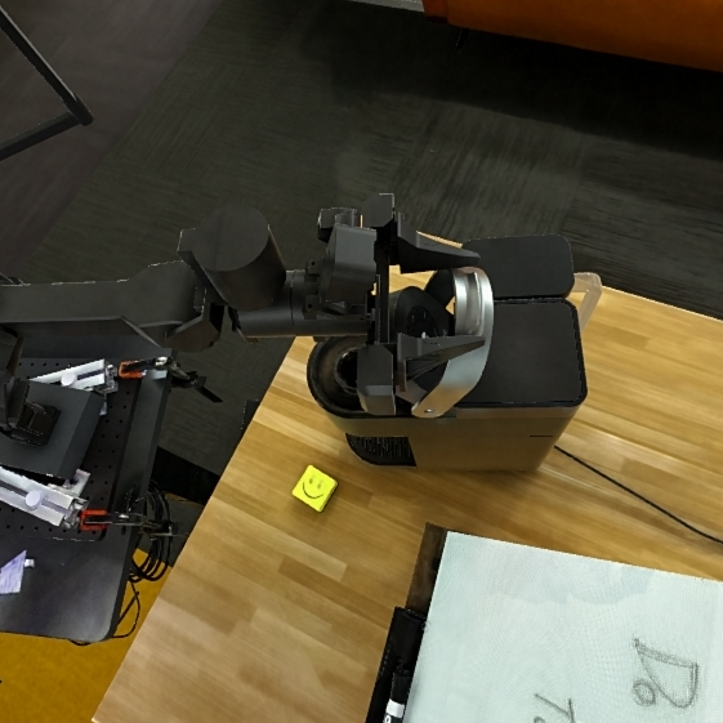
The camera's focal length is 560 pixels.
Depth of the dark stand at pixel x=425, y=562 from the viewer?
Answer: 24.1 inches
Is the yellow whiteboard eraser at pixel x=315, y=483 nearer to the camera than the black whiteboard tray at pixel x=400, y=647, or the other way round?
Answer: the black whiteboard tray
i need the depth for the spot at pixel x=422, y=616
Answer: 22.9 inches
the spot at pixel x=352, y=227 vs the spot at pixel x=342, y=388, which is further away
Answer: the spot at pixel x=342, y=388
